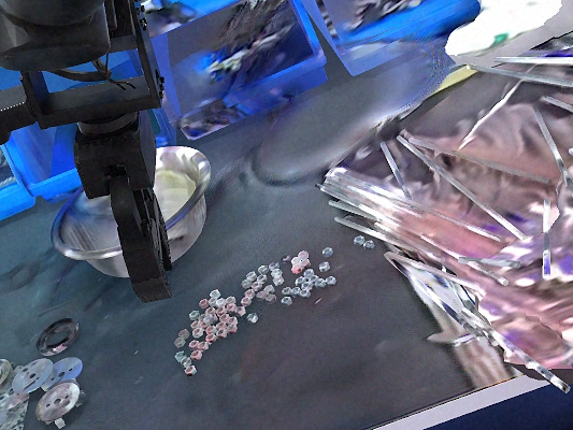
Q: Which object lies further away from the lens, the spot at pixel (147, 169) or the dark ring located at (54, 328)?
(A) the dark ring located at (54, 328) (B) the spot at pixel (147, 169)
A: A
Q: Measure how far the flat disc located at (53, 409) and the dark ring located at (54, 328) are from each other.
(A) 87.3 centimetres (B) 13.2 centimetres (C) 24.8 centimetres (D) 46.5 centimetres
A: B
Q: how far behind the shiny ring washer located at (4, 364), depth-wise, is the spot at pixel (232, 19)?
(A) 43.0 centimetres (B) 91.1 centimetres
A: A
